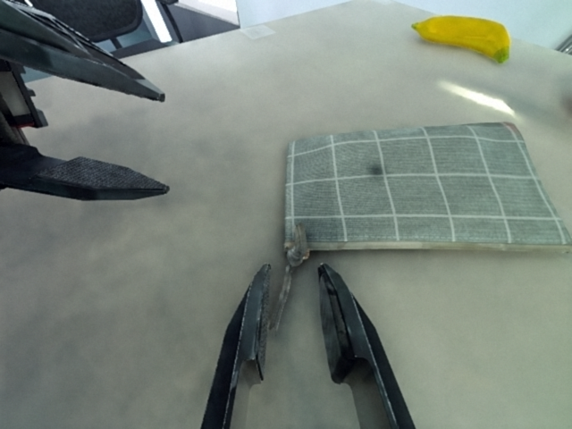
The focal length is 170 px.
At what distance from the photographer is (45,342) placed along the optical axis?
0.11 meters

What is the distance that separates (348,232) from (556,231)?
0.505 ft

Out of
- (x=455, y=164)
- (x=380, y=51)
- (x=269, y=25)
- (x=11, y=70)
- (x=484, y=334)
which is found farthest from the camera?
(x=269, y=25)

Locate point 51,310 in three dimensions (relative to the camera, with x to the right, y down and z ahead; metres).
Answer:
(-0.160, 0.065, 0.115)

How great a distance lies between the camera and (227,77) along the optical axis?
257mm

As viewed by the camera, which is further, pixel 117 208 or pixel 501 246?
pixel 117 208

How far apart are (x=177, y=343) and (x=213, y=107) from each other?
25.1 cm

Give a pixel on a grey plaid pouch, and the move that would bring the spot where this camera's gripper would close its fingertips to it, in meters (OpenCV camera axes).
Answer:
[445,189], offset (0.121, -0.055, 0.024)

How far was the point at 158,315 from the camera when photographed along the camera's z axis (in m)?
0.11

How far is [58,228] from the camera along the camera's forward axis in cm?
14.2

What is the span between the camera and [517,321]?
0.366 feet

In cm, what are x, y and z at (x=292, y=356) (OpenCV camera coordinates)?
(0.4, 8.7, 10.3)

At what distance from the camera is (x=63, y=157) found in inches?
7.09

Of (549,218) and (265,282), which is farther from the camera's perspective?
(549,218)

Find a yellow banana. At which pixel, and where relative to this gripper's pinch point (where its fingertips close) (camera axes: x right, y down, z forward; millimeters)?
[497, 38], offset (334, -316, 161)

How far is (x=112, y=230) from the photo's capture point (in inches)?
5.58

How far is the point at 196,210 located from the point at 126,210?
6.2 cm

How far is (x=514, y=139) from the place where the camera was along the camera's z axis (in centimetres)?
14.9

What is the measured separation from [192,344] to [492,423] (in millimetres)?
172
